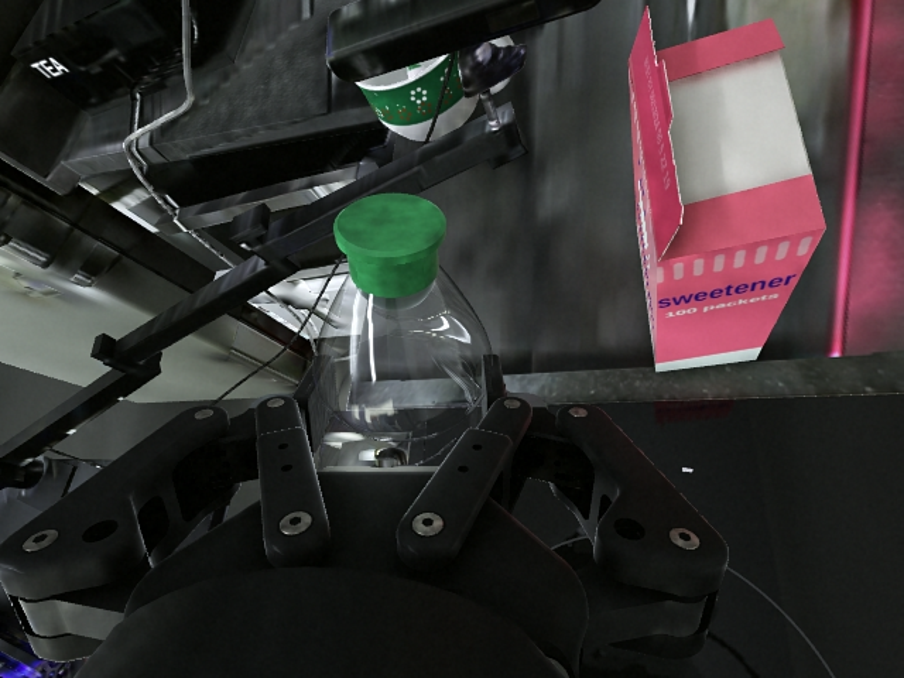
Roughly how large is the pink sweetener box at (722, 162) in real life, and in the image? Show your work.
Real span ≈ 18.3 cm
Edge pixels: (707, 36), (748, 360)
Span in the image = √((748 - 707)² + (360 - 36)²) = 327 px
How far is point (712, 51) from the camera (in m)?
0.235
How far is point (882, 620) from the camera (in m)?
0.240
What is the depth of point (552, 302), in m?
0.383
